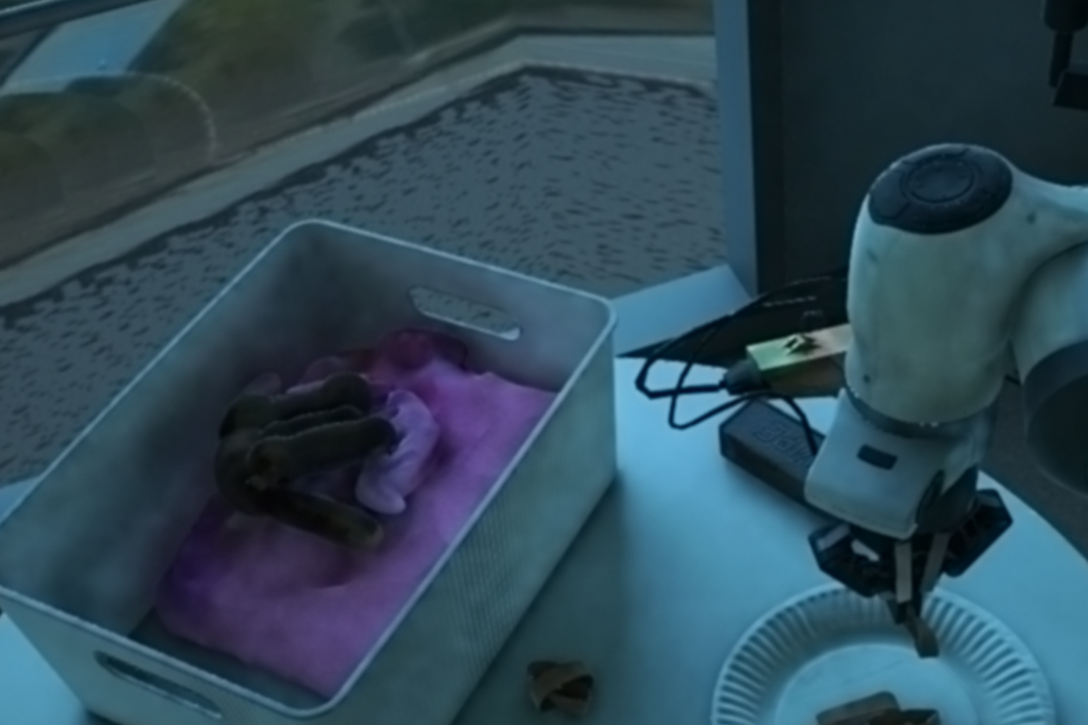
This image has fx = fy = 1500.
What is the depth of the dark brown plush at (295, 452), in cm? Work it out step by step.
True size ≈ 10.4 cm
Edges: (218, 443), (361, 461)
Size in pixels = √((361 − 218)² + (461 − 443)²) = 144 px
Depth = focal length × true size / size in pixels = 1500 × 10.4 / 144 = 108.3 cm
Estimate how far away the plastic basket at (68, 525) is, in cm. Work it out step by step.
True size ≈ 32.0 cm
Edges: (144, 369), (519, 619)
Size in pixels = √((519 − 144)² + (619 − 369)²) = 451 px
Depth = focal length × true size / size in pixels = 1500 × 32.0 / 451 = 106.4 cm
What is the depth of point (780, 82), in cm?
248.2
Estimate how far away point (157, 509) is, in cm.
109.5
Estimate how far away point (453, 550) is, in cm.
92.6
